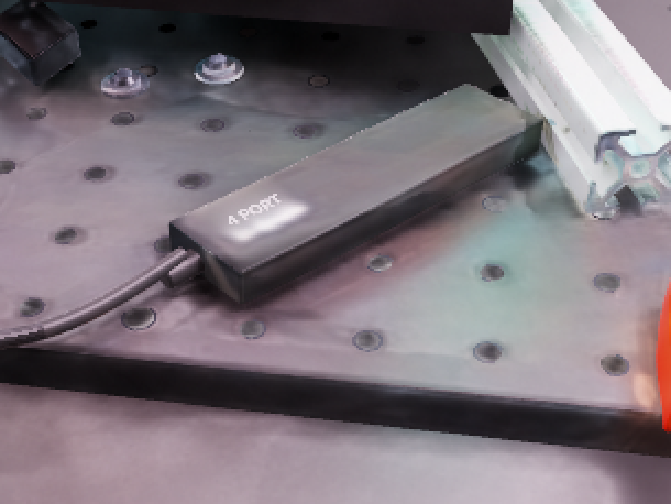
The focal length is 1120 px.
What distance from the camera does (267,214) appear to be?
25.7 centimetres

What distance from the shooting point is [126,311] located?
247 mm

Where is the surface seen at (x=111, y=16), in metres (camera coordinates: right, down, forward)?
(-0.071, -0.074, 0.351)

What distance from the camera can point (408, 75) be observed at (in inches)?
12.69

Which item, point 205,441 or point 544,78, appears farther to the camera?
point 544,78

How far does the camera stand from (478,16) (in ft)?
0.959

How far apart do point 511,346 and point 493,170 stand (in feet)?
0.196

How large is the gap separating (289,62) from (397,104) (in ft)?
0.125

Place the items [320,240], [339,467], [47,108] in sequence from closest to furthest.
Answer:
[339,467], [320,240], [47,108]

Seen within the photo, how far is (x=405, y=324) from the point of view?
0.803 feet

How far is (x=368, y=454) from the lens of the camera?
0.233 metres

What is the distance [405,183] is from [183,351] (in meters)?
0.067

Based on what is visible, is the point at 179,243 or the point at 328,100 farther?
the point at 328,100

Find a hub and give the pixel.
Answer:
(425, 139)

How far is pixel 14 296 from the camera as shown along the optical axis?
25.1 centimetres

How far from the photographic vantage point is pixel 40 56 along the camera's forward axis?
0.307 m

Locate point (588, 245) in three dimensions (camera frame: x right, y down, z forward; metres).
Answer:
(0.058, -0.001, 0.265)

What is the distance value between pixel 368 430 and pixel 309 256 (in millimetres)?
42
